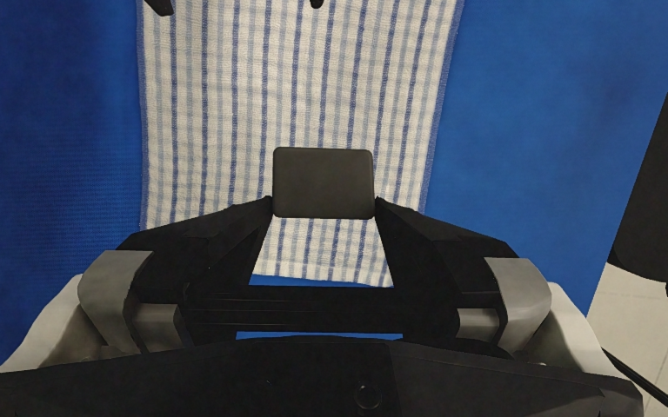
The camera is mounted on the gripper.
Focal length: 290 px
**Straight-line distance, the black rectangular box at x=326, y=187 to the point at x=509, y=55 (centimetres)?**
I get 23.9 centimetres.

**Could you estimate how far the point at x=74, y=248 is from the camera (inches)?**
Approximately 11.6 inches.

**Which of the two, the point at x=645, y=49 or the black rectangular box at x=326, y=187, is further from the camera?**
The point at x=645, y=49, by depth.

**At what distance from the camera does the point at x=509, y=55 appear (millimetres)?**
Approximately 270 millimetres.

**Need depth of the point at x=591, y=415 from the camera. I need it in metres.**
0.063 metres or so.

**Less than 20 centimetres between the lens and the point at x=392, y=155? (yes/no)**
No

